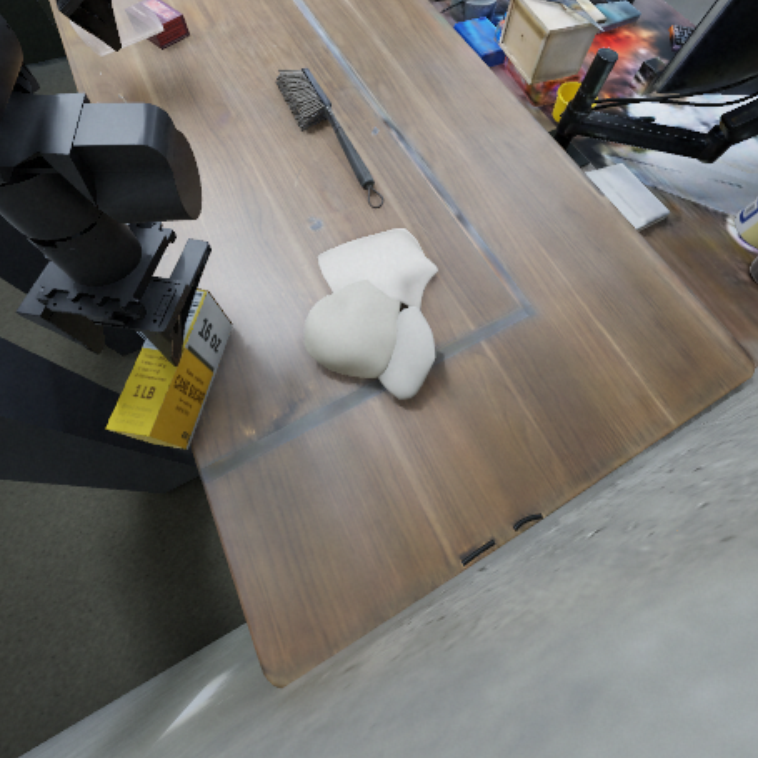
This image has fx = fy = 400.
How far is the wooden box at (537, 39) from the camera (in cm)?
84.1
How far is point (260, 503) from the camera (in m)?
0.461
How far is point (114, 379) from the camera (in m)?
1.366
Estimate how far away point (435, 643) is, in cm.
30.1
